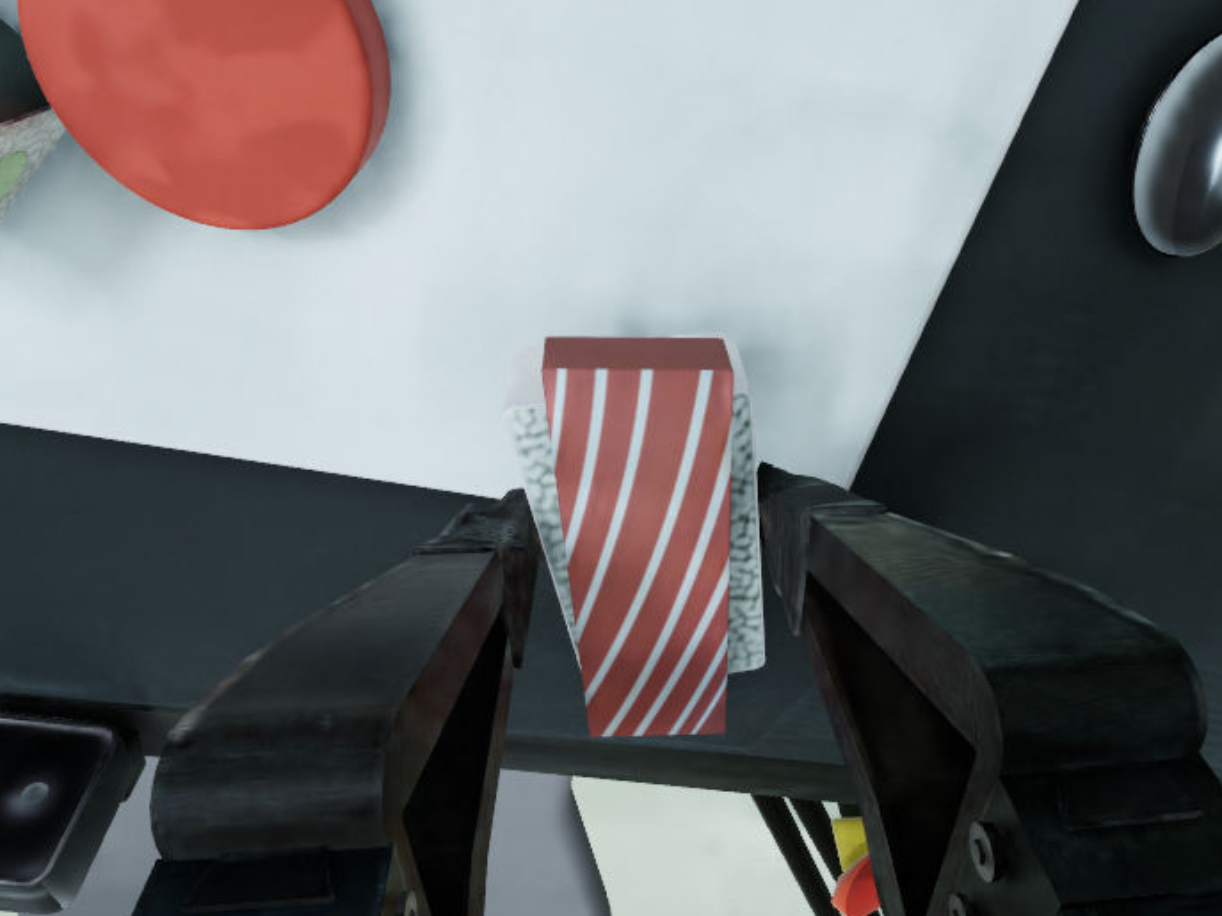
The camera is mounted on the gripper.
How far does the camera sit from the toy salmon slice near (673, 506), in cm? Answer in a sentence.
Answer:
The camera sees the toy salmon slice near (673, 506) at a depth of 12.0 cm.
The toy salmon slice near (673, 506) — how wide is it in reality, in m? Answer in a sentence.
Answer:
In reality, the toy salmon slice near (673, 506) is 0.025 m wide.
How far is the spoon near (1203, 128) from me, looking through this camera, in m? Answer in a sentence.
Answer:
Relative to the camera, the spoon near (1203, 128) sits at a depth of 0.162 m.
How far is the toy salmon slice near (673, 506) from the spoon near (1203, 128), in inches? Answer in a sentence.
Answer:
Measured in 3D, the distance from the toy salmon slice near (673, 506) to the spoon near (1203, 128) is 5.4 in.
